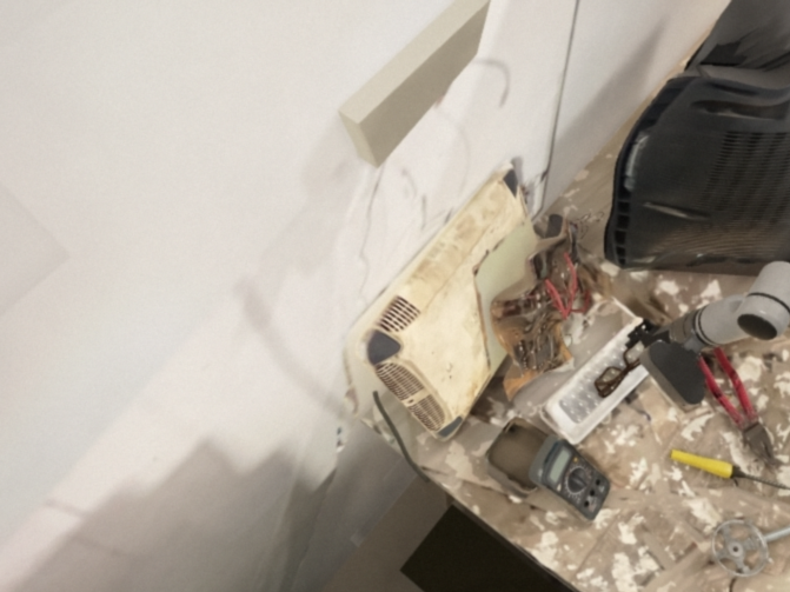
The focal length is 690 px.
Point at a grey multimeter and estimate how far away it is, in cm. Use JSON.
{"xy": [577, 479], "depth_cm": 102.5}
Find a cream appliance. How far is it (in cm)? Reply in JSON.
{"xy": [444, 325], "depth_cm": 99.7}
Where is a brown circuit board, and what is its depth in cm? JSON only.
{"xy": [535, 308], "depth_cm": 108.6}
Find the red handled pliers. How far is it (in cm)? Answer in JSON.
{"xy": [758, 437], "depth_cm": 111.7}
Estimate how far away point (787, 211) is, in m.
1.04
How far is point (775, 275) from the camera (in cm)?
80.6
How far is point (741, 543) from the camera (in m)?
1.06
